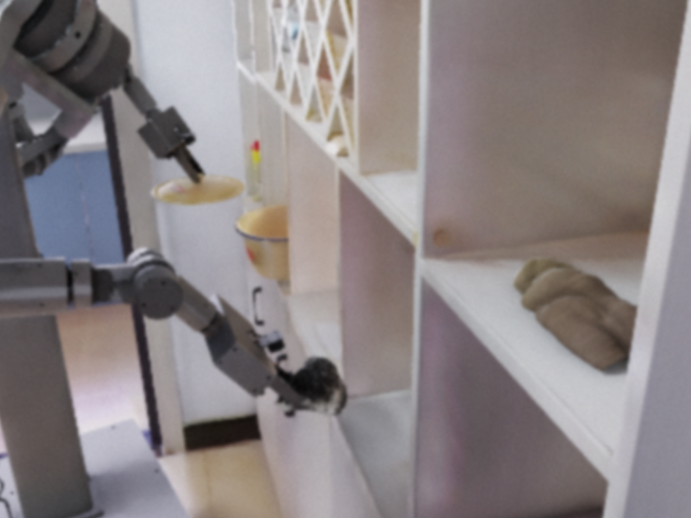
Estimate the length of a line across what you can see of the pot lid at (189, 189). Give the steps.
Real span ≈ 22.4 cm
Edges: (153, 189), (243, 189)
Span in pixels = 243 - 153 = 90 px
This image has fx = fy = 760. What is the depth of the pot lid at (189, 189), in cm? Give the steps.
Distance = focal length * real span / span in pixels = 760 * 22.4 / 90 = 189.2 cm
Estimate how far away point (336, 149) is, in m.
1.093
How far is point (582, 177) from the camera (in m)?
0.803
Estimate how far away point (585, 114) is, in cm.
77.5
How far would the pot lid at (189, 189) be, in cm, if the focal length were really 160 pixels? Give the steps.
Distance = focal length * real span / span in pixels = 160 * 22.4 / 90 = 39.8 cm
